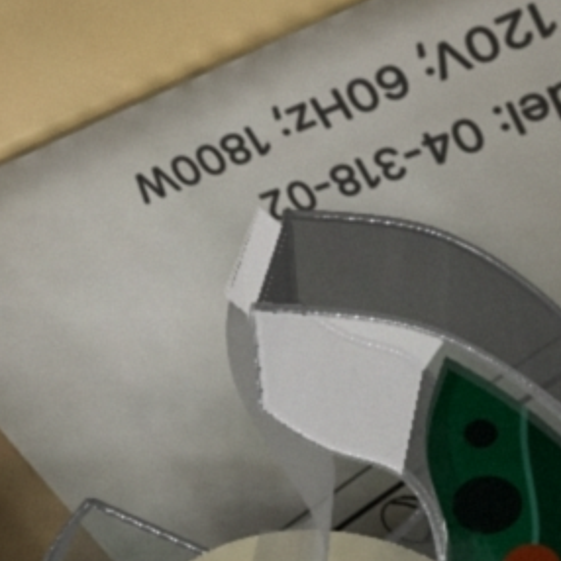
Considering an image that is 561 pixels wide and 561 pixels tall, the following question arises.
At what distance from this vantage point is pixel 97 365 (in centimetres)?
15.7

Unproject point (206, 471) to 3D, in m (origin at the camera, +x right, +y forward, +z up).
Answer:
(-0.009, 0.164, -0.024)

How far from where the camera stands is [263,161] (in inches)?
5.29

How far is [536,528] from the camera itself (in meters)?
0.118

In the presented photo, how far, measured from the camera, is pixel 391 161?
0.130 meters

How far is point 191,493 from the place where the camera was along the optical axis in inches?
6.56

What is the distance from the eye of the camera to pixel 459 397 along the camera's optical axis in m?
0.114

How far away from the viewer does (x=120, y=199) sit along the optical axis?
0.142 meters

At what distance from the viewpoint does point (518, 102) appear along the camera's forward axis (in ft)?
0.404

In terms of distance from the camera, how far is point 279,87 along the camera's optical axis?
12.9 centimetres

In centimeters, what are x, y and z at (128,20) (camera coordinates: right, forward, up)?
(-0.4, 3.8, 0.7)

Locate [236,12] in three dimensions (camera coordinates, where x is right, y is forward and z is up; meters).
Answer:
(-0.001, 0.037, 0.007)
